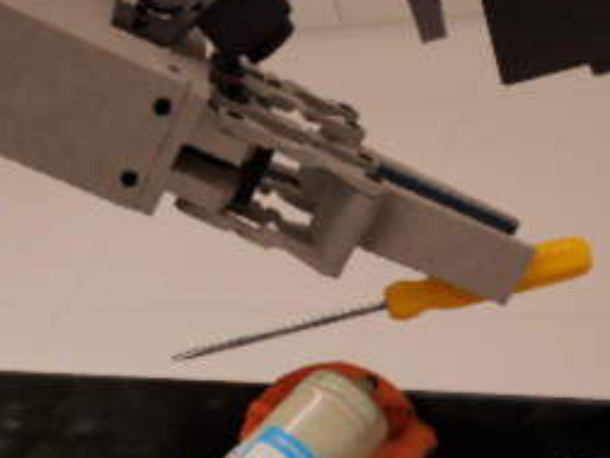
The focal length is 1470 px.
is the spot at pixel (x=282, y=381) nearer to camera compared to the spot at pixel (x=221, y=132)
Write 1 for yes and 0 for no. 0
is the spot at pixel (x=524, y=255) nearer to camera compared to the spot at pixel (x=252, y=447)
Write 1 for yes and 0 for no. 1
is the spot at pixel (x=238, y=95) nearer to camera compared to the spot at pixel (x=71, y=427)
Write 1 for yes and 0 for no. 1
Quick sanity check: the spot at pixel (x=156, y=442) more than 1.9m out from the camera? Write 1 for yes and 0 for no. 0
